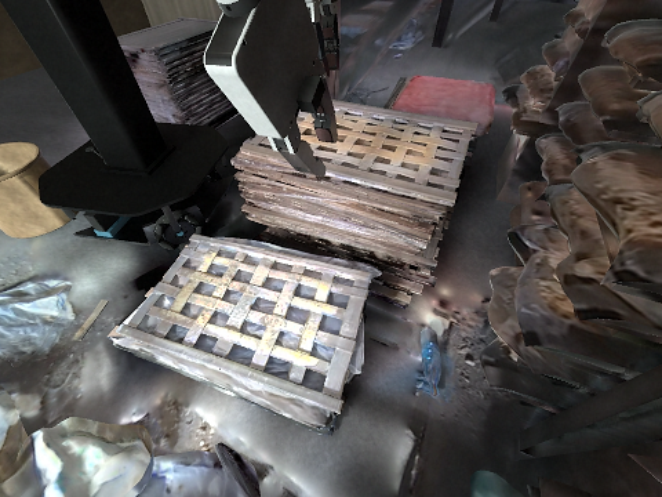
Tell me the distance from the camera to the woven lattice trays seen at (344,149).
The woven lattice trays seen at (344,149) sit 28.4 in from the camera.
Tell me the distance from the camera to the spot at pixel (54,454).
The spot at pixel (54,454) sits 22.3 in from the camera.
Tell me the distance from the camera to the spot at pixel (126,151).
The spot at pixel (126,151) sits 33.7 in from the camera.
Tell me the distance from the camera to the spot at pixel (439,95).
The spot at pixel (439,95) sits 47.2 in from the camera.
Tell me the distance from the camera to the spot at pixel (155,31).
The spot at pixel (155,31) sits 56.3 in from the camera.
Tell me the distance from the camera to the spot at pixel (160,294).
The spot at pixel (160,294) sits 28.8 in from the camera.
